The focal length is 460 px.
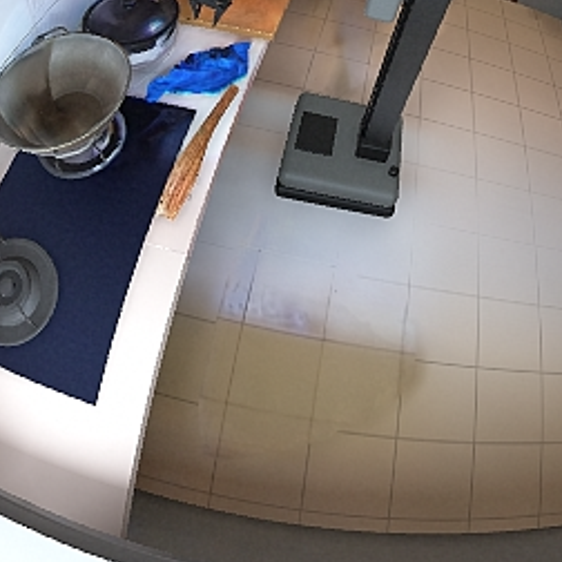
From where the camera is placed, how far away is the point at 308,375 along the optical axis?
1628 mm

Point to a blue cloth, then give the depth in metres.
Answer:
[195,79], 1.107 metres

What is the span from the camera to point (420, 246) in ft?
6.017

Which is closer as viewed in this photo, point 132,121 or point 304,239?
point 132,121

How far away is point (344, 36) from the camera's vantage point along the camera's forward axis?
2265 mm

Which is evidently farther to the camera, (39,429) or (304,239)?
(304,239)

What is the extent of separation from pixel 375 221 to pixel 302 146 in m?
0.444

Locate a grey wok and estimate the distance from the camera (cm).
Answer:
(88,72), 98.1 cm

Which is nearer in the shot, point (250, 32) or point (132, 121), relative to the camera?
point (132, 121)

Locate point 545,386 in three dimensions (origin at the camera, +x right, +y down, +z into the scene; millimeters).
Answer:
(1039, 485, 1633)

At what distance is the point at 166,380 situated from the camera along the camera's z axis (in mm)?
1590

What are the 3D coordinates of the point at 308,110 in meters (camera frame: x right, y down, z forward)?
(0.104, -0.700, 1.796)

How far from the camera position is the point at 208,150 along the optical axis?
41.09 inches

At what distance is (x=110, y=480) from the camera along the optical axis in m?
0.783

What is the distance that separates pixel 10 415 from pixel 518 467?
1644 mm

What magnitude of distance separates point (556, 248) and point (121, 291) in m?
1.872

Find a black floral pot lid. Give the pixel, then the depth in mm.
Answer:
[128,14], 1004 mm

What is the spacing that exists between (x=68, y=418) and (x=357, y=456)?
1.033 metres

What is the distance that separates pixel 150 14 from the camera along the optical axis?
3.337ft

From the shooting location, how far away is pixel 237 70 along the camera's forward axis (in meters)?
1.121
